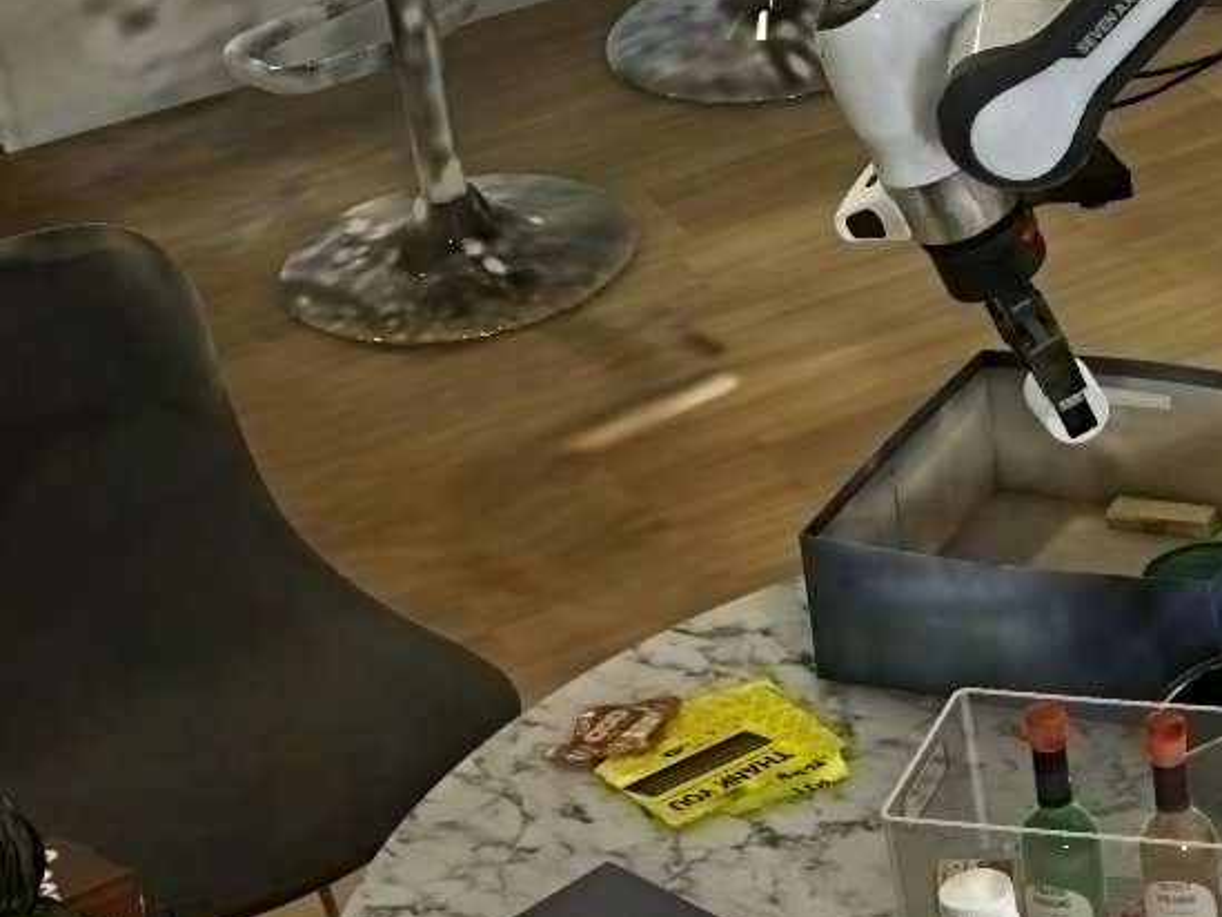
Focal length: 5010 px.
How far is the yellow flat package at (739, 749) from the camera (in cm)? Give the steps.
Actual size: about 14.8 cm
Edges: (612, 784), (823, 727)
Size in pixels = sqrt((823 - 612)^2 + (784 - 727)^2) = 219 px
Depth = focal length * actual size / size in pixels = 5010 * 14.8 / 219 = 338.6 cm
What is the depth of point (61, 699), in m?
4.061
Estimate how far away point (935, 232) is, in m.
3.293
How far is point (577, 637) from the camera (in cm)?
495.2
